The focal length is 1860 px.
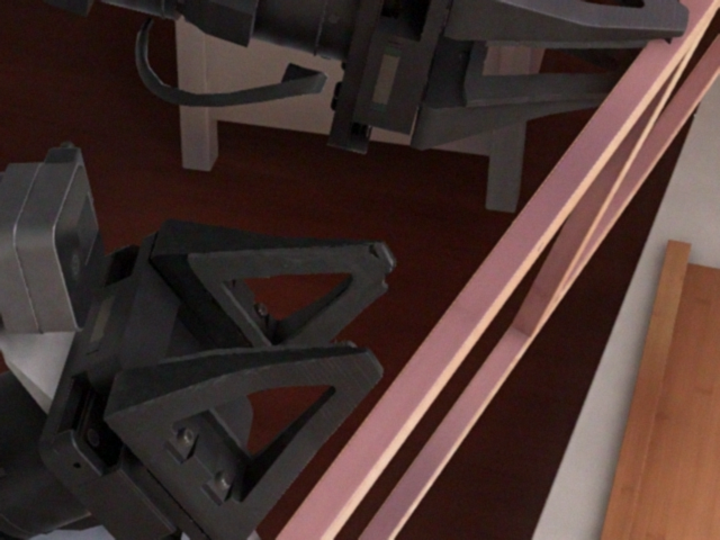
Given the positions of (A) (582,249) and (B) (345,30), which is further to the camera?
(A) (582,249)

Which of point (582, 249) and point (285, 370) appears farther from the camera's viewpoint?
point (582, 249)

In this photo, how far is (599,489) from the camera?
1233 mm

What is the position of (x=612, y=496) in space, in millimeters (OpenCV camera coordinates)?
(165, 148, 1215)

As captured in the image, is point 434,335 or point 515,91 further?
point 515,91

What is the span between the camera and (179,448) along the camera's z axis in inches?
22.69

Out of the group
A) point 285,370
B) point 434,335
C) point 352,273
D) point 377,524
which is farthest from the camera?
point 377,524

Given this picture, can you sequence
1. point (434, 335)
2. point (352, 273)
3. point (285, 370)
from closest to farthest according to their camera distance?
point (434, 335) → point (285, 370) → point (352, 273)

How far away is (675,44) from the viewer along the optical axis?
0.589 m

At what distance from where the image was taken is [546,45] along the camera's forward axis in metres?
0.576

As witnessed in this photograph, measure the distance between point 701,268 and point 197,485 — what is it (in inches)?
34.28

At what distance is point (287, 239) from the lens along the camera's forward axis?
0.619m

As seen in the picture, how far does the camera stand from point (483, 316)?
51.1 centimetres

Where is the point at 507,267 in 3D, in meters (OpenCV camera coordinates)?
(0.042, -0.001, 0.523)

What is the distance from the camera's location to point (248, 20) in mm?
572

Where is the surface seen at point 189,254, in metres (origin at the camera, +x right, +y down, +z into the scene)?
(-0.057, -0.005, 0.622)

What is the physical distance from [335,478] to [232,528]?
129 millimetres

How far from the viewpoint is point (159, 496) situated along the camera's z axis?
58.5 centimetres

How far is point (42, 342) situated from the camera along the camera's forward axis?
601 millimetres

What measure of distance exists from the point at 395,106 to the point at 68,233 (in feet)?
0.367

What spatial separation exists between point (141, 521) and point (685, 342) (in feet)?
2.635

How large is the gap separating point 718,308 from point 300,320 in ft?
2.540

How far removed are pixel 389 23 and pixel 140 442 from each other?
15.0cm
